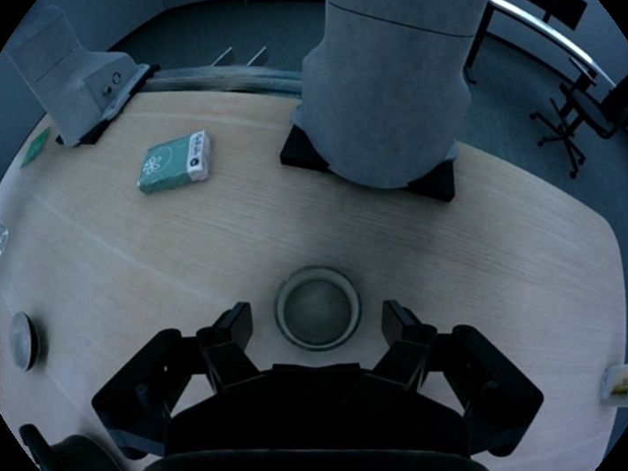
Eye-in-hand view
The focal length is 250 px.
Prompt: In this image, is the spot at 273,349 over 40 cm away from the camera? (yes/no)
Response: No

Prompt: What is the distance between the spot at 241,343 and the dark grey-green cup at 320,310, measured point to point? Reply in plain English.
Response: Approximately 7.5 cm.

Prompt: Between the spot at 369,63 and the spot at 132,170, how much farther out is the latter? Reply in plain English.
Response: Roughly 12.0 cm.

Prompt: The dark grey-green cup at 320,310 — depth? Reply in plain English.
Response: Roughly 18.3 cm from the viewpoint.

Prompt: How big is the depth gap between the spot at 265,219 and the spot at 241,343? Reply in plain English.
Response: About 9.7 cm.

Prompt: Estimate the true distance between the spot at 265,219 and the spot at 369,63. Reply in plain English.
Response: approx 15.0 cm

